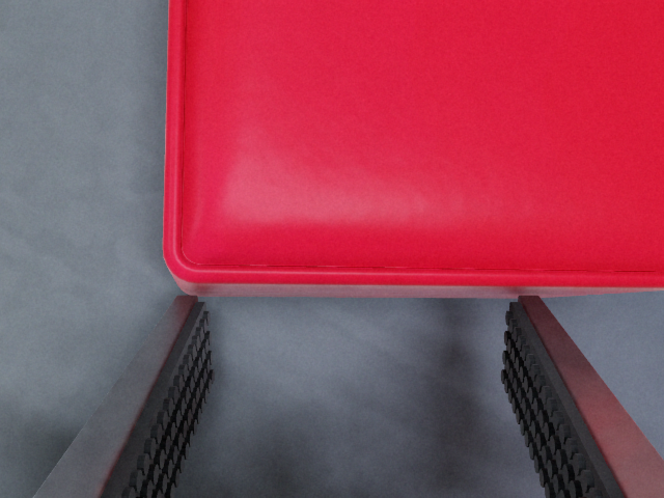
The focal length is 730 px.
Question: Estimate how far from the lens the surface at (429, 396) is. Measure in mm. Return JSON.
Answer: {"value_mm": 198}

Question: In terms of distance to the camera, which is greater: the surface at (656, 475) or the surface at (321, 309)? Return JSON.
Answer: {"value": "surface at (321, 309)"}

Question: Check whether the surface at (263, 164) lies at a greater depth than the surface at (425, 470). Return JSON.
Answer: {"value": false}

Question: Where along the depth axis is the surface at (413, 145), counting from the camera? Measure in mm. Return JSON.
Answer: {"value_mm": 122}

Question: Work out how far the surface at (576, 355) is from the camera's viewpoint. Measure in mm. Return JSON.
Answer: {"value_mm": 132}

